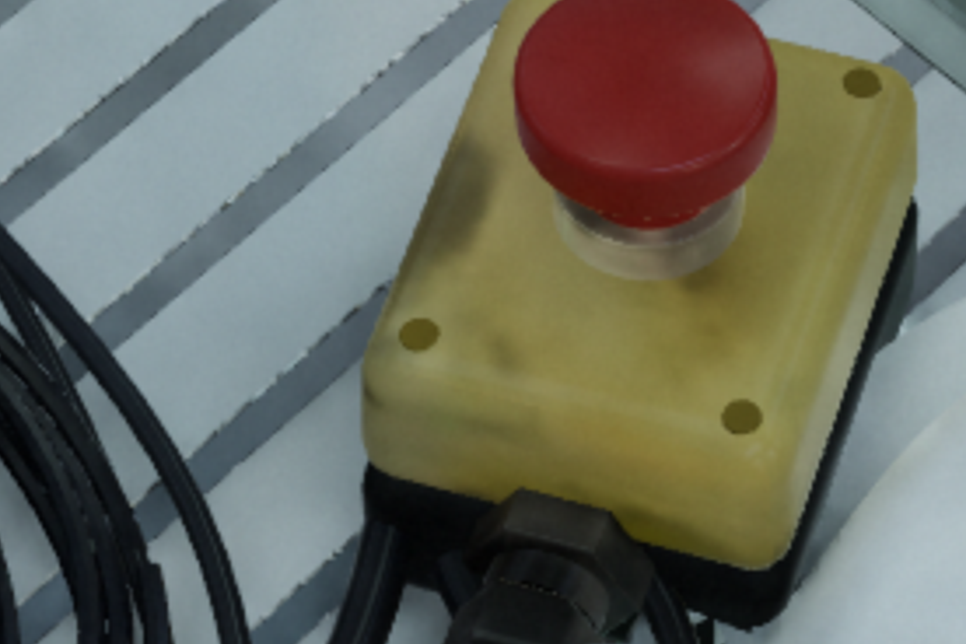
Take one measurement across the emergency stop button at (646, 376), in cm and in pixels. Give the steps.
Real span ~ 7.8 cm
Edge pixels: (395, 275), (840, 454)
Span in pixels = sqrt((840 - 395)**2 + (454 - 275)**2) = 480 px
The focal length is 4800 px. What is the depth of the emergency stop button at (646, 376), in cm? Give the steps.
Distance = focal length * real span / span in pixels = 4800 * 7.8 / 480 = 78.0 cm
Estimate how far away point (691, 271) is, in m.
0.745
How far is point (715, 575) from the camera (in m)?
0.756
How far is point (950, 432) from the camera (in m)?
0.722
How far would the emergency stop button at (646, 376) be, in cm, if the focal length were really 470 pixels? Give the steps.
Distance = focal length * real span / span in pixels = 470 * 7.8 / 480 = 7.6 cm
